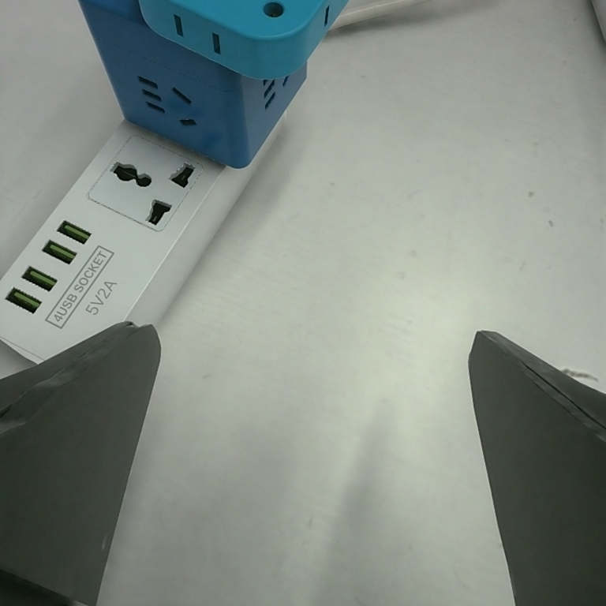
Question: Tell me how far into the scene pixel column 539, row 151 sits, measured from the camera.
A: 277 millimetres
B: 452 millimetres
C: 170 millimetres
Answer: A

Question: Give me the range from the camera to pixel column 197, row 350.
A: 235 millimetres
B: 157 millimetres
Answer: A

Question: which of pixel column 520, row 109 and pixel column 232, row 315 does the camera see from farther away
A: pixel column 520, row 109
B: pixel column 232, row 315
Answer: A

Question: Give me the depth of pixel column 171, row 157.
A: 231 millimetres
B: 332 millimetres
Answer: A

